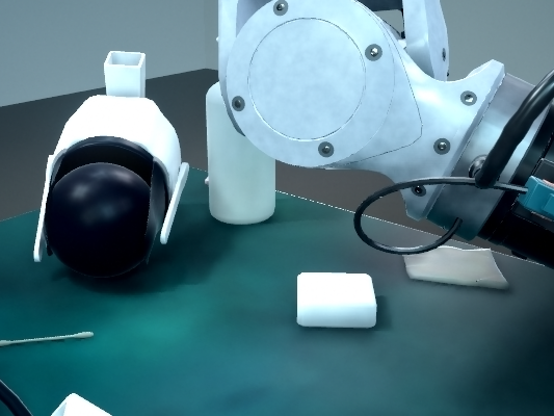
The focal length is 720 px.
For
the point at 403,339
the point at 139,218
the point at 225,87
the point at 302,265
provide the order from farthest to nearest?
the point at 302,265 → the point at 139,218 → the point at 403,339 → the point at 225,87

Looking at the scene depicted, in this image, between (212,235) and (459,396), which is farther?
(212,235)

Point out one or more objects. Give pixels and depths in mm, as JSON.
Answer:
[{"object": "white sponge block", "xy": [337, 308], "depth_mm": 523}, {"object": "off-white irregular sheet", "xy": [465, 266], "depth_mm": 619}, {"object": "white cotton swab", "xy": [81, 336], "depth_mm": 513}]

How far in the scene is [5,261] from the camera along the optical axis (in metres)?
0.636

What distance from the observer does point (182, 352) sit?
0.500 m

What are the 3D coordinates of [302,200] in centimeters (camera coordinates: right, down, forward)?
(2.8, -0.9, 78.5)

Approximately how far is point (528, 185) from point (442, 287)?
1.105 ft

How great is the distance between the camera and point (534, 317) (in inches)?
21.55

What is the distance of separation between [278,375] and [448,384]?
11.0 centimetres

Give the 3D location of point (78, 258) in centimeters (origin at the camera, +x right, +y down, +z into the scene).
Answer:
(-15.8, 4.0, 56.5)

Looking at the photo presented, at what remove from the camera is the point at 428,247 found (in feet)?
1.047

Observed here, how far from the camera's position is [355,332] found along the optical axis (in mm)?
526

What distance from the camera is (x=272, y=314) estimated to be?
549 millimetres

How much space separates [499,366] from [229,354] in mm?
183

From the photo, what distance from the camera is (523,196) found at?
10.53 inches

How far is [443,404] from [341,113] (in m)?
0.228

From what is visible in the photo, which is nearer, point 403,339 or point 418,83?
point 418,83

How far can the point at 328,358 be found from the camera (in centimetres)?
49.4
